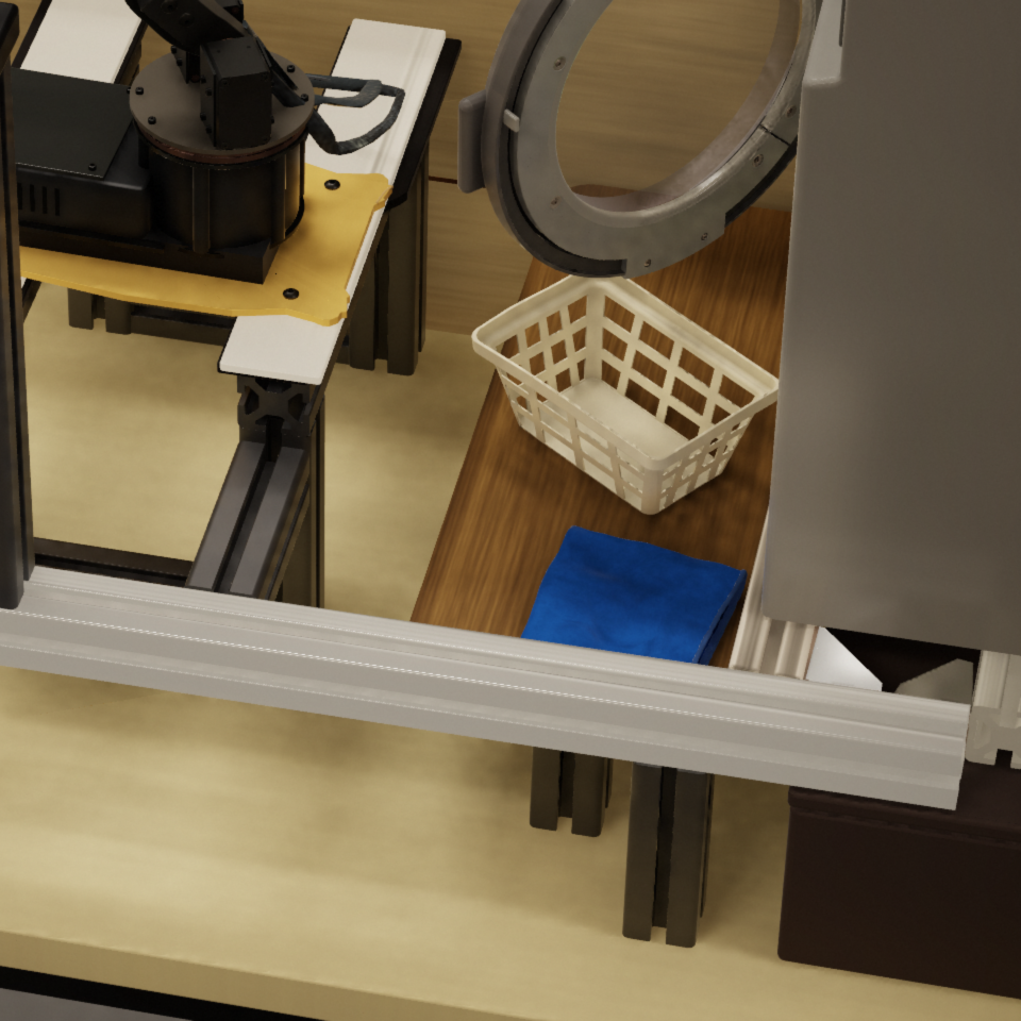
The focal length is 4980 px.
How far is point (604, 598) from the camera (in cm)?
262.5
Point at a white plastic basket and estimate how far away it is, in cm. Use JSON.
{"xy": [650, 455], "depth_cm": 263.6}
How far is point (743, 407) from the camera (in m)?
2.667
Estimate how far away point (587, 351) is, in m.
2.774
